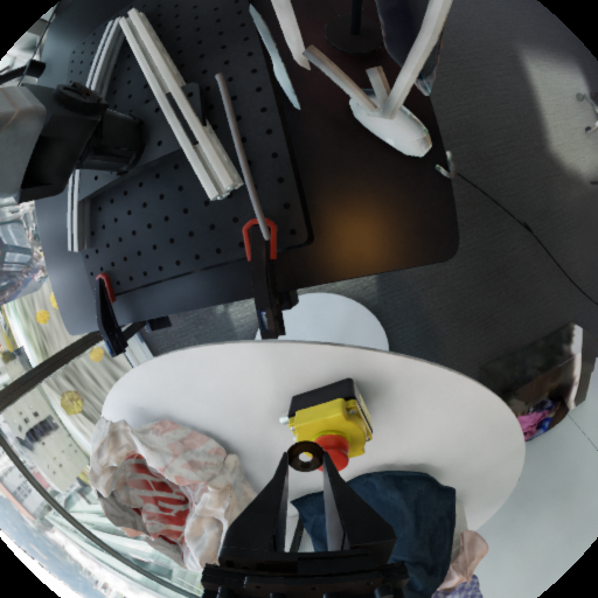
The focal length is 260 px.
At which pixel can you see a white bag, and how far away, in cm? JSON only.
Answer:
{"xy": [179, 477], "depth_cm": 26.0}

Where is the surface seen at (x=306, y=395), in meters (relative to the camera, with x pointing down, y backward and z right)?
(0.112, -0.292, 0.009)

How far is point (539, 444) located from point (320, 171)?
1.737 meters

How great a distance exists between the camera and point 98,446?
0.897 ft

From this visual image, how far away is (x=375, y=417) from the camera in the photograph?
11.90 inches

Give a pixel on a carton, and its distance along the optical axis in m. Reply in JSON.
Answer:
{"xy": [540, 379], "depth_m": 0.841}

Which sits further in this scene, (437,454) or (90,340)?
(90,340)

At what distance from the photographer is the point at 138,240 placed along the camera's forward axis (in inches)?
10.17

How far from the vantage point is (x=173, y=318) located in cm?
126.8

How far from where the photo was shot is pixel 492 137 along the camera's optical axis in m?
0.805

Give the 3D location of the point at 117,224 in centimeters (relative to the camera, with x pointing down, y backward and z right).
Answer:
(-8.9, -25.6, -21.8)

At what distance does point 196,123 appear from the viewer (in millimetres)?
190

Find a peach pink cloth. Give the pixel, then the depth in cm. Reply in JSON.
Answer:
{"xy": [468, 544], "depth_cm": 22.4}

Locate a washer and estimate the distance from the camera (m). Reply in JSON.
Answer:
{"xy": [311, 446], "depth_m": 0.146}

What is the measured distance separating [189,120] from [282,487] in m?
0.288

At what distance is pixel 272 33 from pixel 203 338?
128.5cm

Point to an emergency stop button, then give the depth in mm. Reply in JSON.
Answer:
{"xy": [325, 415], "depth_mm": 241}

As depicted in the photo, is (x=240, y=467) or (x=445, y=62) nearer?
(x=240, y=467)

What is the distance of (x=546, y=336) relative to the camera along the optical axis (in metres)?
1.022

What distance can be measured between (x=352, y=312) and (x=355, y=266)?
0.900 metres

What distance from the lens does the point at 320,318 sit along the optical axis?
3.781 ft

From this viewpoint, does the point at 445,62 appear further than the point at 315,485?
Yes
